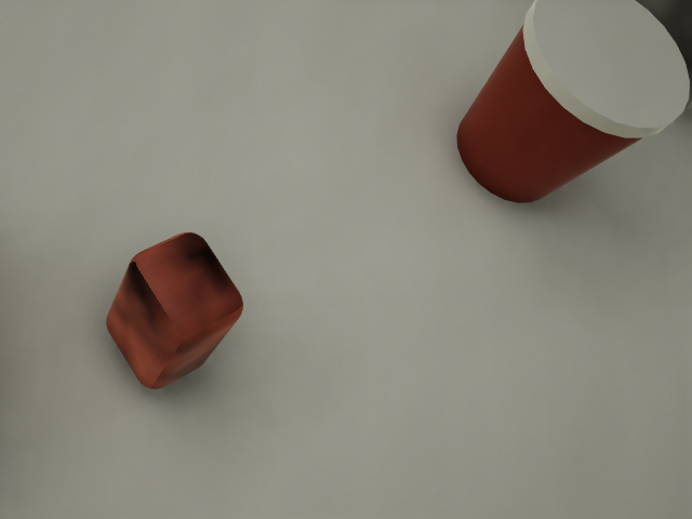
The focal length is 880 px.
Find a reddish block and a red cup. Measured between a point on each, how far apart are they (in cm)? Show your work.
Reddish block: pixel (173, 295), depth ≈ 18.7 cm
Red cup: pixel (566, 91), depth ≈ 23.5 cm
Gap across the image ≈ 11.3 cm
Depth gap = 23.5 - 18.7 = 4.8 cm
Distance = √(gap across the image² + depth gap²) = √(11.3² + 4.8²) = 12.3 cm
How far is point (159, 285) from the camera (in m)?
0.188
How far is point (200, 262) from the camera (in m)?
0.193
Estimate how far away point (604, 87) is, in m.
0.240
